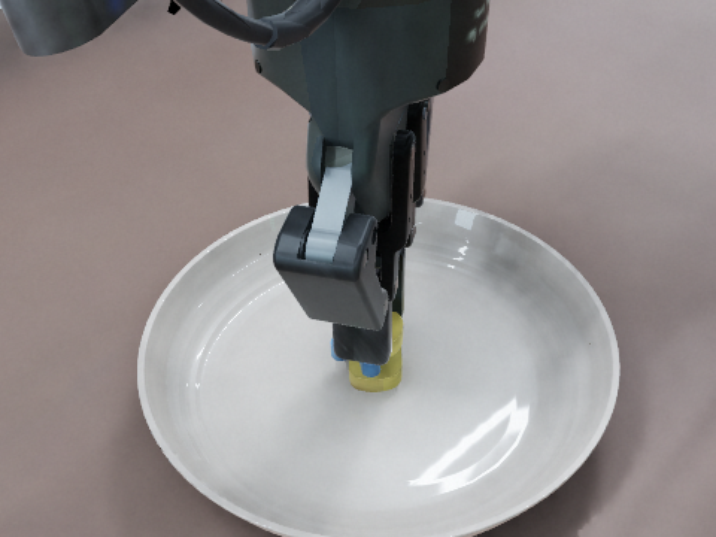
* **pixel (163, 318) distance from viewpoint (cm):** 38.1
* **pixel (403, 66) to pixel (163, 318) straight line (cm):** 18.6
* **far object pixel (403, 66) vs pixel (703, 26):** pixel (703, 26)
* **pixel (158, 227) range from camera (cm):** 47.2
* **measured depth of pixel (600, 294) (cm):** 42.3
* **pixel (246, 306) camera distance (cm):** 41.4
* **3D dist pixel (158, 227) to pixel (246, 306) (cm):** 9.0
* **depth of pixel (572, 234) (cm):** 45.8
